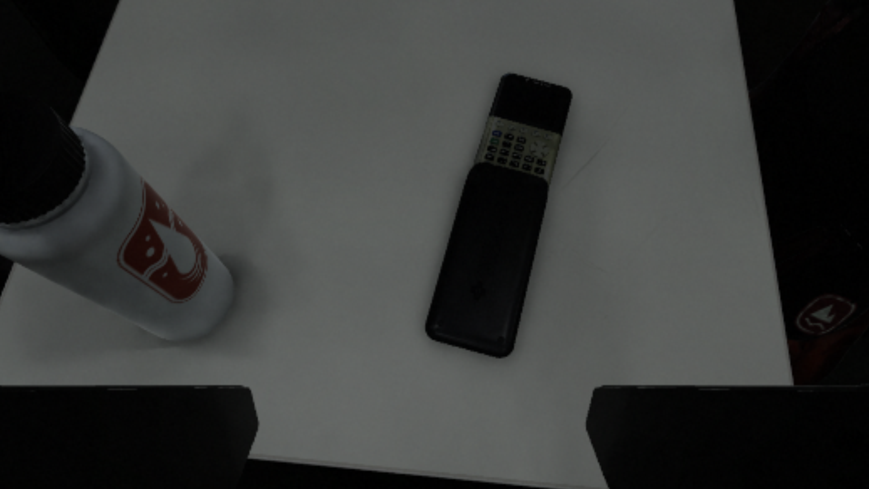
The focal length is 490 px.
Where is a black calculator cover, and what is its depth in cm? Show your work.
Pixel: (461, 302)
Edge pixels: (447, 249), (530, 270)
Size in pixels = √((530 - 447)² + (270 - 249)²) = 86 px
True size ≈ 8.4 cm
Distance = focal length × true size / size in pixels = 490 × 8.4 / 86 = 47.9 cm
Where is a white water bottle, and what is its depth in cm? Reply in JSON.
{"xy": [111, 208], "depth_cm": 28.9}
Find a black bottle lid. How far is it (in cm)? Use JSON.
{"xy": [35, 153], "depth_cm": 25.4}
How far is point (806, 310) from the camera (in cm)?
63.3
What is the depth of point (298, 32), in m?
0.593
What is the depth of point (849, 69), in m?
0.516
